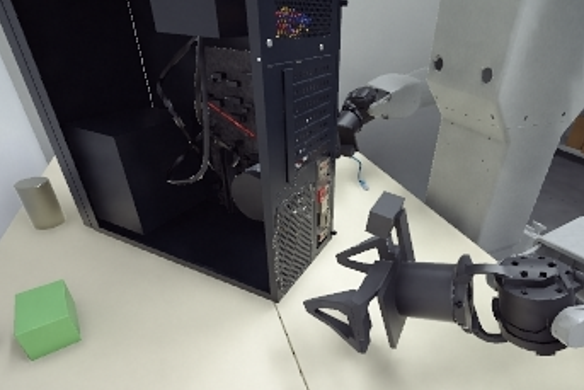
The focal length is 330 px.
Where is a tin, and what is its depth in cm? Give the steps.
Pixel: (45, 196)
Edges: (29, 179), (53, 228)
Size in pixels = √((53 − 29)² + (228 − 179)²) = 55 px
Physical size ≈ 9.6 cm
Distance = focal length × physical size / size in pixels = 330 × 9.6 / 55 = 57.6 cm
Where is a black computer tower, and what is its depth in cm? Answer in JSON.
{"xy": [184, 186], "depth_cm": 65.3}
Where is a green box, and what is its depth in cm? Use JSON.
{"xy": [41, 314], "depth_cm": 40.5}
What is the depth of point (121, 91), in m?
0.616
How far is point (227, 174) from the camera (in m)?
0.606
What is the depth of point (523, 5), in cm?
47.3
